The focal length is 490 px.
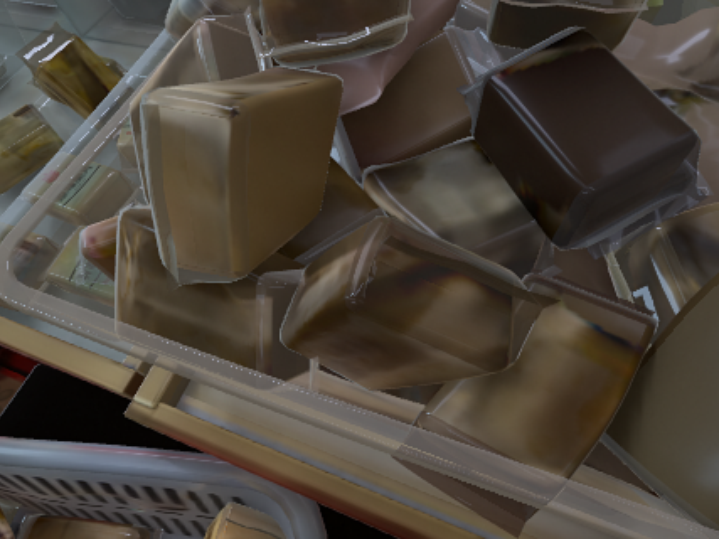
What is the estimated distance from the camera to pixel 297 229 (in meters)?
0.169

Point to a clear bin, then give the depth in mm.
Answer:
(569, 499), 123 mm

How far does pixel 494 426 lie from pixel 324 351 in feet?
0.178

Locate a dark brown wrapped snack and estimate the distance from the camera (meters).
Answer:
[564, 145], 0.154 meters

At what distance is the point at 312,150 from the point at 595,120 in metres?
0.091

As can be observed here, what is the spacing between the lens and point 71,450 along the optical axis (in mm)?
301

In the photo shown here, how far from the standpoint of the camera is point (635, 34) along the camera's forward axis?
0.924 feet

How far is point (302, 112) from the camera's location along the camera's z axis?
14.3 cm

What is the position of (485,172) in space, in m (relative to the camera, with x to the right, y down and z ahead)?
(0.049, -0.037, 0.190)

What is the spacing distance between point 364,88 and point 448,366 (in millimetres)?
110

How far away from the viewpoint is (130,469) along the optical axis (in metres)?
0.293

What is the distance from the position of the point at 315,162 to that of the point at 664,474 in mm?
139

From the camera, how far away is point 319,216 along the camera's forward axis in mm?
187

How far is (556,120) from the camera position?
159 millimetres

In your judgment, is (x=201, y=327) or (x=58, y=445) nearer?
(x=201, y=327)

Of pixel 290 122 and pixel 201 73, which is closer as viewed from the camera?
pixel 290 122

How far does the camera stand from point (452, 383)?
0.149m

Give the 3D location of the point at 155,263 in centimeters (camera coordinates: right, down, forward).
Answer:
(-7.1, -0.2, 16.8)

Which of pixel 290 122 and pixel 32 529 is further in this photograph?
pixel 32 529
